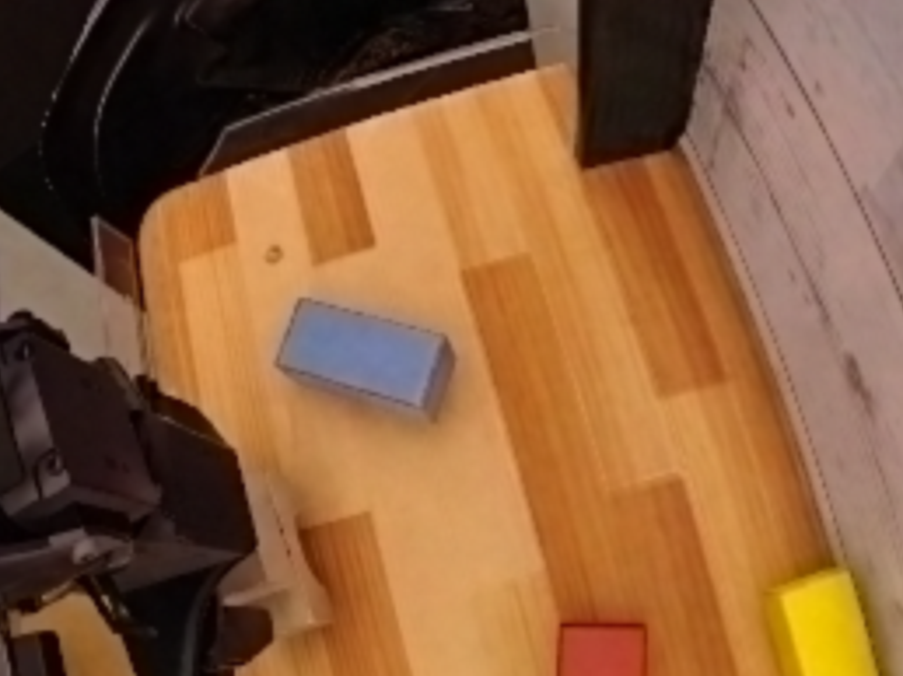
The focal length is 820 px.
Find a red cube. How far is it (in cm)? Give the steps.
Pixel: (607, 674)
Endpoints: (556, 665), (646, 665)
Span in pixels = 646 - 556 = 90 px
Real span: about 3.1 cm
Depth = focal length * real span / span in pixels = 820 * 3.1 / 90 = 28.2 cm
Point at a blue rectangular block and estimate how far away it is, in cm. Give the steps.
Pixel: (355, 345)
Endpoints: (284, 333), (447, 382)
Span in pixels = sqrt((447 - 284)^2 + (382 - 333)^2) = 170 px
Real span: about 6.5 cm
Depth = focal length * real span / span in pixels = 820 * 6.5 / 170 = 31.4 cm
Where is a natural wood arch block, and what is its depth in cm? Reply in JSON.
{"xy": [302, 600], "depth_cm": 28.7}
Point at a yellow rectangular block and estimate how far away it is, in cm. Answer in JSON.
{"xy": [834, 639], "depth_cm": 25.5}
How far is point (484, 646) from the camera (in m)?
0.302
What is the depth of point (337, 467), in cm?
32.3
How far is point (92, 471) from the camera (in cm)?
13.1
